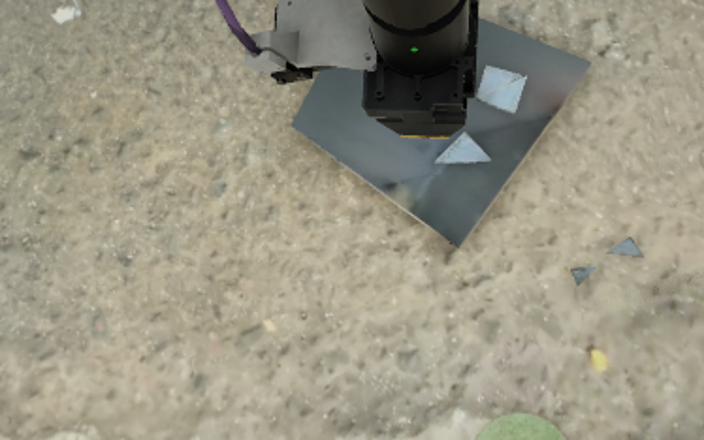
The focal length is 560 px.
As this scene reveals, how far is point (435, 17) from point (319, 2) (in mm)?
101

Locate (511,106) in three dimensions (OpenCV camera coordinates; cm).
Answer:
(12.7, -9.0, 44.3)

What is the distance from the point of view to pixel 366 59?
34.8 centimetres

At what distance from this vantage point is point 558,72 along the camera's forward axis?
1.461ft

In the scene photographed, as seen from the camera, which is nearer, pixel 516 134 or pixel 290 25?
pixel 290 25

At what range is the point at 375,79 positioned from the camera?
0.350 m

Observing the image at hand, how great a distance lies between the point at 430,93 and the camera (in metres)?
0.342

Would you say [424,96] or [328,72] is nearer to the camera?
[424,96]

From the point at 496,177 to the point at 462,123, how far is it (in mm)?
84

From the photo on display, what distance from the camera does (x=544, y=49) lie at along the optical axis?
450 millimetres

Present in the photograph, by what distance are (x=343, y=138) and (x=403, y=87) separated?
0.418 ft

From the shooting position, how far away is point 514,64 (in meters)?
0.453

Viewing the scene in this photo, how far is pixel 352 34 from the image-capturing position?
0.348 metres

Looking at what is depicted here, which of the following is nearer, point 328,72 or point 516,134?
point 516,134

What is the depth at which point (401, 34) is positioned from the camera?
29.9 cm

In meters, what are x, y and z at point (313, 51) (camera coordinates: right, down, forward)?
(-0.021, -0.099, 0.355)

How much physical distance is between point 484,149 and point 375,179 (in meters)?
0.090
